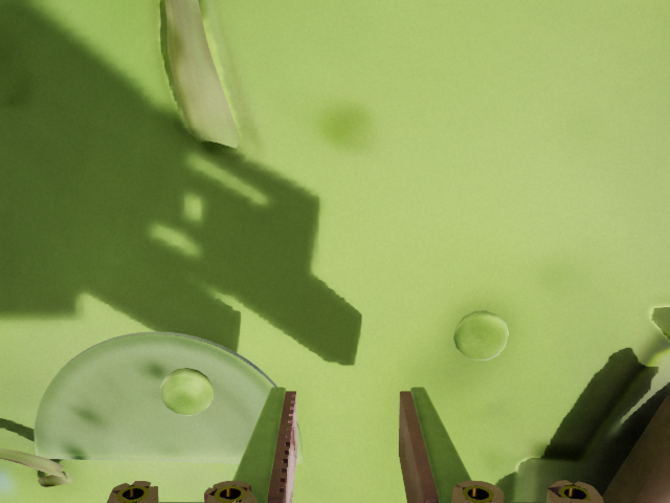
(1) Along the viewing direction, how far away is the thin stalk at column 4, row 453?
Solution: 9.0 in.
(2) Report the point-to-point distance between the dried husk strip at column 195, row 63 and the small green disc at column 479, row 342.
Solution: 4.5 in.
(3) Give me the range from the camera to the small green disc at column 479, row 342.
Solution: 8.6 in.
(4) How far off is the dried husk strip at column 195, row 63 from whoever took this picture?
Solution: 7.4 in.
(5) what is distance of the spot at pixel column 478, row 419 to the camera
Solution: 9.5 in.
